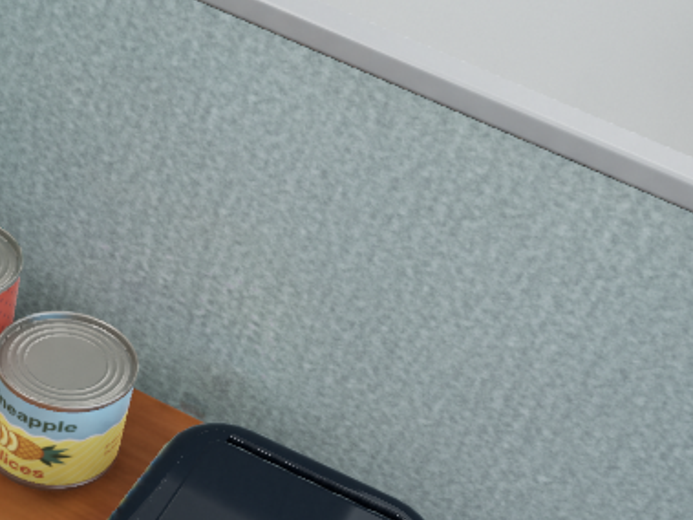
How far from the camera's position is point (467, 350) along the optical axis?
22.57 inches

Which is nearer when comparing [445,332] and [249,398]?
[445,332]

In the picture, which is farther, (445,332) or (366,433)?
(366,433)

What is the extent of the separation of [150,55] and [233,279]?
0.118 m

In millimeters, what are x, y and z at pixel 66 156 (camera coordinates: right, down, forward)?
(-140, -52, 604)

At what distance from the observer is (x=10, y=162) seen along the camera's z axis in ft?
2.031

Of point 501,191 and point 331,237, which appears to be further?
point 331,237

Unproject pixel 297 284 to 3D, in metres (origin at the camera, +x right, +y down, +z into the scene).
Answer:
(-0.024, 0.012, 0.591)

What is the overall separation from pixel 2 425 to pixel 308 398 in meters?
0.151

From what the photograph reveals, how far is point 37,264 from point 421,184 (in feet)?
0.746

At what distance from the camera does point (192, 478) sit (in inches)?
21.02

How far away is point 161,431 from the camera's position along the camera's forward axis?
0.637 meters

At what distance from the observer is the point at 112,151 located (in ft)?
1.944

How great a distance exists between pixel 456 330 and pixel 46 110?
228mm

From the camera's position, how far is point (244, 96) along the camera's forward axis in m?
0.552

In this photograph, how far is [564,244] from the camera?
1.737 ft

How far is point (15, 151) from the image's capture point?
0.614m

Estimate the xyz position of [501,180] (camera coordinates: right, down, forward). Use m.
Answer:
(0.067, -0.035, 0.525)

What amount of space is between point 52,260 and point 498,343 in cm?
24.2

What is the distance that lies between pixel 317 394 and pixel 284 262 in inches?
2.97

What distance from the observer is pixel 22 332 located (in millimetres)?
589

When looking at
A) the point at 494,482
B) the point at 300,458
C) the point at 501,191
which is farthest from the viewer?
the point at 494,482

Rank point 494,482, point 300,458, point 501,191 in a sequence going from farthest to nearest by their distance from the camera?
point 494,482
point 300,458
point 501,191
